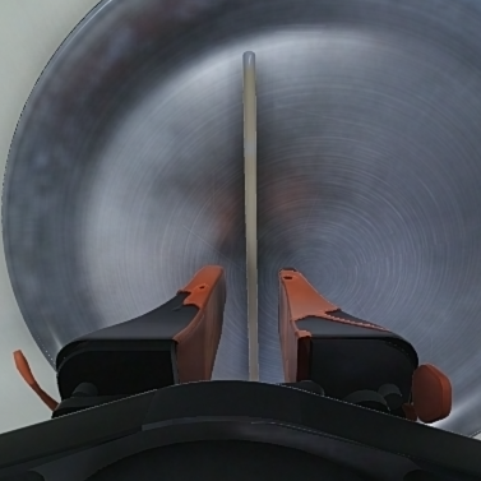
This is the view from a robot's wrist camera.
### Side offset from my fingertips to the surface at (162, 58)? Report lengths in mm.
Left by 31 millimeters.

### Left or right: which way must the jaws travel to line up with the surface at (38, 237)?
Left.

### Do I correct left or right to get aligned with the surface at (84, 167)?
Left.

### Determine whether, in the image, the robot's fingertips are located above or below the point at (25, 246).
Below.

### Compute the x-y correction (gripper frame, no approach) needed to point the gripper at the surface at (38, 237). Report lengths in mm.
Left by 90 millimeters; up by 20 millimeters.

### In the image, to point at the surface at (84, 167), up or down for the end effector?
Up.

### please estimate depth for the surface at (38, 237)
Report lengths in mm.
150 millimeters.

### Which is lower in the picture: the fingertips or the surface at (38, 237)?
The fingertips.

